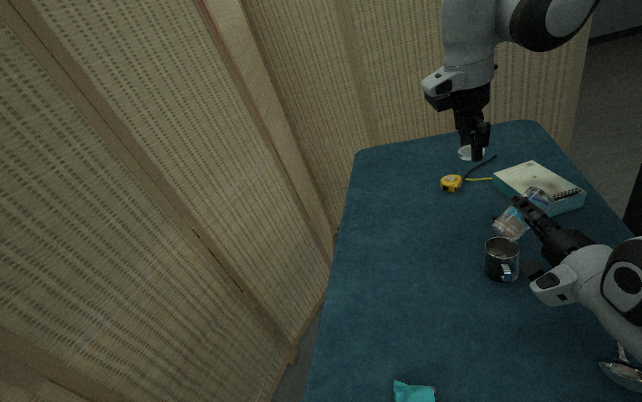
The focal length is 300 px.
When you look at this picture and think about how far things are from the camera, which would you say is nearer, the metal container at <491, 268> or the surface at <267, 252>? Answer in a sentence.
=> Looking at the metal container at <491, 268> and the surface at <267, 252>, what sits nearer the lens is the metal container at <491, 268>.
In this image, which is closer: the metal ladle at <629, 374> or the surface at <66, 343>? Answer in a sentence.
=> Of the two, the metal ladle at <629, 374> and the surface at <66, 343>, the one nearest the camera is the metal ladle at <629, 374>.
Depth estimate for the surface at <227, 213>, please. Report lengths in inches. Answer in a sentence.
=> Seen from the camera, the surface at <227, 213> lies at a depth of 44.5 inches.
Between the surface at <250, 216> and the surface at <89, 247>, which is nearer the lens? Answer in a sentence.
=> Comparing how far the surface at <89, 247> and the surface at <250, 216> are from the camera, the nearer is the surface at <89, 247>.
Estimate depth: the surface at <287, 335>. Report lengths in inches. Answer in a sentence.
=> The distance between the lens and the surface at <287, 335> is 57.6 inches.
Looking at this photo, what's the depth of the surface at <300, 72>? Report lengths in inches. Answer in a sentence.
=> Looking through the camera, the surface at <300, 72> is about 63.4 inches away.
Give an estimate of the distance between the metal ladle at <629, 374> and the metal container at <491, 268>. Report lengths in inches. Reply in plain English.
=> Straight-line distance, the metal ladle at <629, 374> to the metal container at <491, 268>: 9.8 inches.
